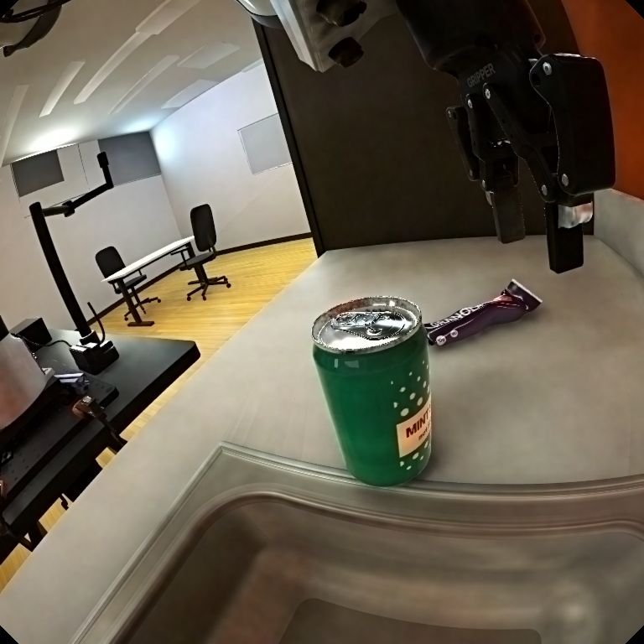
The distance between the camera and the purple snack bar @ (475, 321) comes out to 266 millimetres.
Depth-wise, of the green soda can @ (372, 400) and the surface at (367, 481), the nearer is the green soda can @ (372, 400).
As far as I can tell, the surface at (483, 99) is 122 millimetres from the camera.
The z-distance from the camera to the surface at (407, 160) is 516 millimetres.
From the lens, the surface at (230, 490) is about 187 millimetres away.
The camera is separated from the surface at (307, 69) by 476 millimetres.
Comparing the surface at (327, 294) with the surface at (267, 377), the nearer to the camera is the surface at (267, 377).
